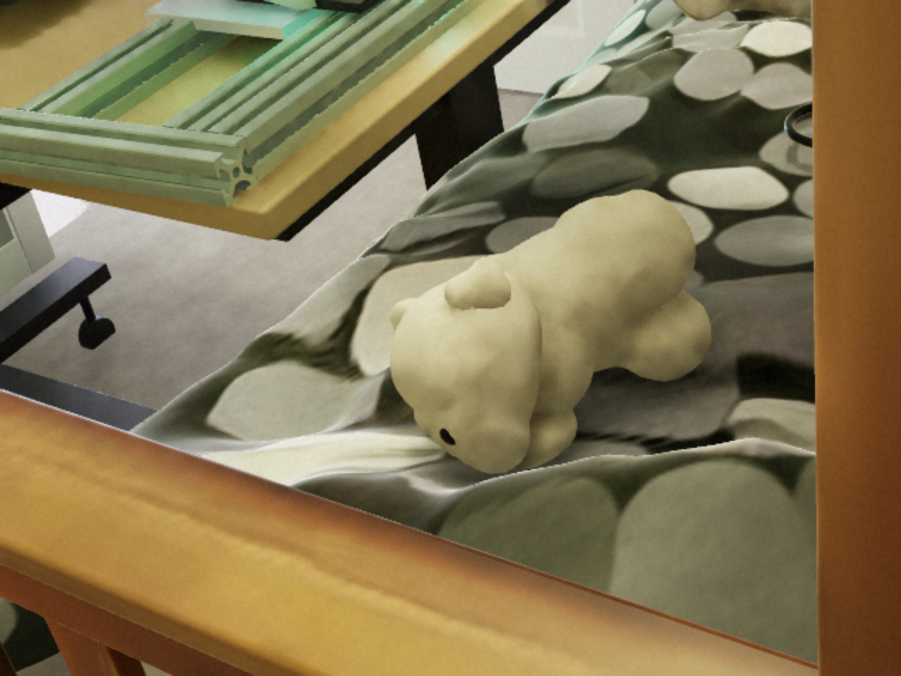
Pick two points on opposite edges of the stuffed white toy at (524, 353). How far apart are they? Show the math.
Actual size ~ 14.9 cm
Edge pixels: (413, 414), (695, 260)
Apparent size = sqrt((695 - 413)**2 + (414 - 260)**2) = 321 px
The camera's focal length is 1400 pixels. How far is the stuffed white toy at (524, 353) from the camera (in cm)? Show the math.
Distance = focal length * actual size / apparent size = 1400 * 14.9 / 321 = 65.0 cm
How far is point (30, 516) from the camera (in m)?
0.47
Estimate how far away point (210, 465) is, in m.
0.47
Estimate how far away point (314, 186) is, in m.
1.02
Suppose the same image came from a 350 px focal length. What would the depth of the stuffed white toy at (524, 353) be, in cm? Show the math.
Distance = focal length * actual size / apparent size = 350 * 14.9 / 321 = 16.2 cm
